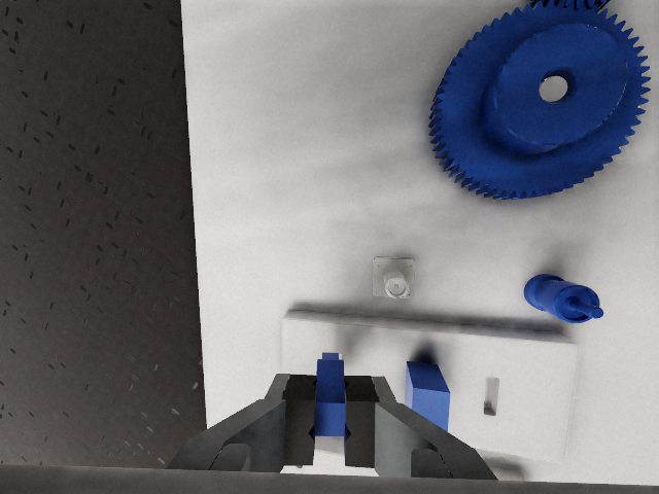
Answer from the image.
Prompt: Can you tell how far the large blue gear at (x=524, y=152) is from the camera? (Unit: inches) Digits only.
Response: 3.0

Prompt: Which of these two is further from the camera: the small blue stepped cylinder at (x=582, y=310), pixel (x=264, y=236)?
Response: pixel (x=264, y=236)

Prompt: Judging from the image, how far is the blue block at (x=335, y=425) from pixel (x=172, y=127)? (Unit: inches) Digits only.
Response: 6.0

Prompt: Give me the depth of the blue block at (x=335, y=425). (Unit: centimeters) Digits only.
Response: 6.7

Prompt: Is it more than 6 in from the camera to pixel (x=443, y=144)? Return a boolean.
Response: false

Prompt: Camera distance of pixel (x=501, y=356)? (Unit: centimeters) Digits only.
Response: 8.8

